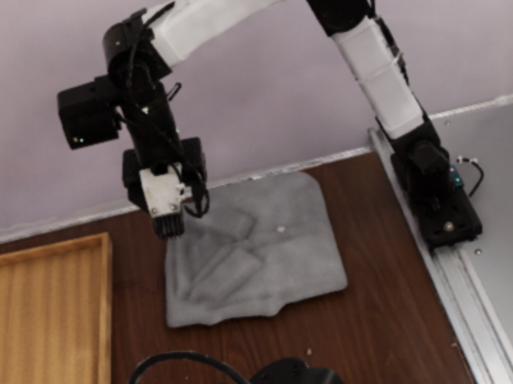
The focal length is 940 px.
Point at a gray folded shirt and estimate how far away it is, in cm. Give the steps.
Position in the image: (244, 264)
Edge pixels: (164, 267), (332, 234)
Size in pixels = sqrt((332 - 164)^2 + (267 - 234)^2) = 171 px
Real size: about 24.2 cm
Distance from the camera = focal length * real size / size in pixels = 940 * 24.2 / 171 = 133.0 cm
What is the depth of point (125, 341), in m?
1.255
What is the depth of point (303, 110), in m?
1.500
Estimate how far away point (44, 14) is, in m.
1.304
